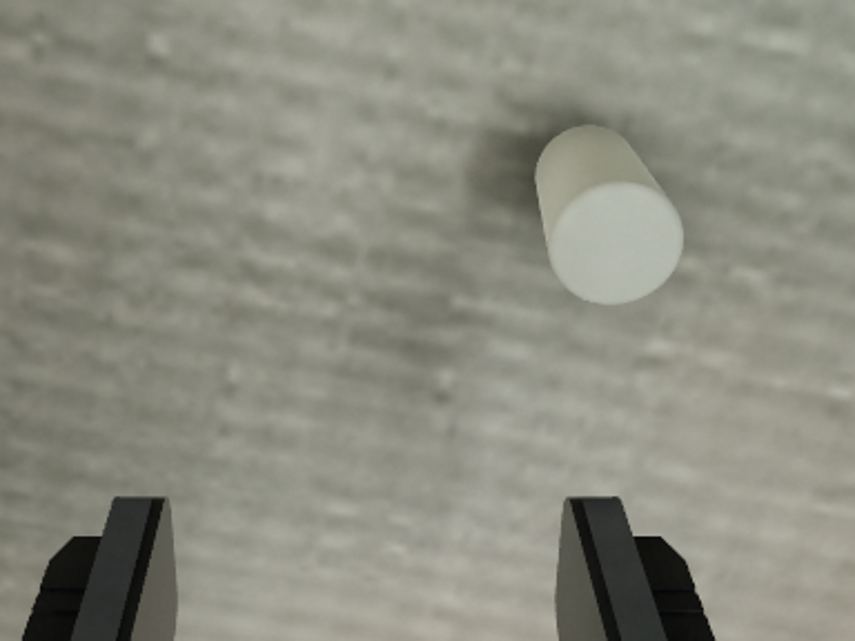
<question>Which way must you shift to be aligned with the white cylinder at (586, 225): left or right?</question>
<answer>right</answer>
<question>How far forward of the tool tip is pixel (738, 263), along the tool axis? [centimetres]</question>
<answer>6.2 centimetres</answer>
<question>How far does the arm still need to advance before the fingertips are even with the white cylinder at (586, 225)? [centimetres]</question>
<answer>3.2 centimetres</answer>
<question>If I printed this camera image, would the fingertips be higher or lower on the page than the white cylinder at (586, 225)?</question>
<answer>lower</answer>
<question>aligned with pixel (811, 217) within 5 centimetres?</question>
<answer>no</answer>
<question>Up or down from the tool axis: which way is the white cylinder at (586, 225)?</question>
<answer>up</answer>
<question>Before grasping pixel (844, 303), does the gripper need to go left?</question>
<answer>no</answer>
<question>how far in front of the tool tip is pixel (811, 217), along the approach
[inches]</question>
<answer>2.4 inches</answer>
